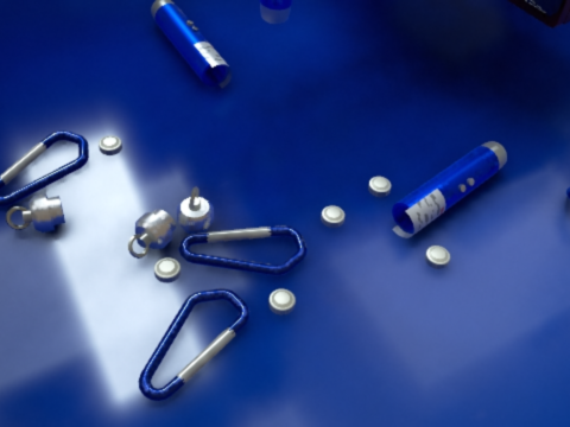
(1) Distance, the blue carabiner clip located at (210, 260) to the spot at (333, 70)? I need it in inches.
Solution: About 5.1 inches
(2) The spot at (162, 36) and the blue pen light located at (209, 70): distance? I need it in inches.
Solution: About 1.4 inches
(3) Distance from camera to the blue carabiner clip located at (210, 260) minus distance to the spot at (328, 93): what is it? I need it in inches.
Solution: About -2.8 inches
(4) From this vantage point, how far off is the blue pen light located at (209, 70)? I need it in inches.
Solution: About 12.4 inches
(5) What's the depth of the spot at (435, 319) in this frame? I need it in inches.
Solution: About 9.2 inches
